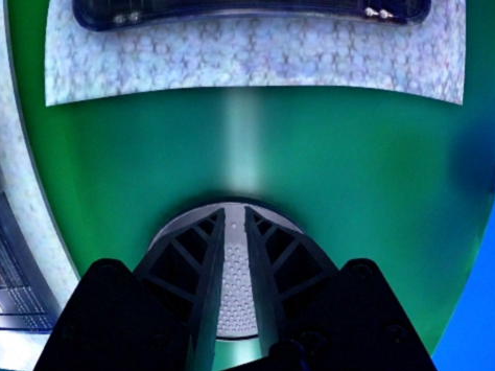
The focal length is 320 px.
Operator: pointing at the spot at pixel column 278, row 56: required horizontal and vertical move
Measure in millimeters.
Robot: right by 20, then up by 66
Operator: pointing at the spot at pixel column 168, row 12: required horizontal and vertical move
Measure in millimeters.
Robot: left by 26, then up by 86
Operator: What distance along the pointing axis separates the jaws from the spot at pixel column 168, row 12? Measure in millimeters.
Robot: 24
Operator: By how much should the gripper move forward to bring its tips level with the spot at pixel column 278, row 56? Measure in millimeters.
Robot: 32
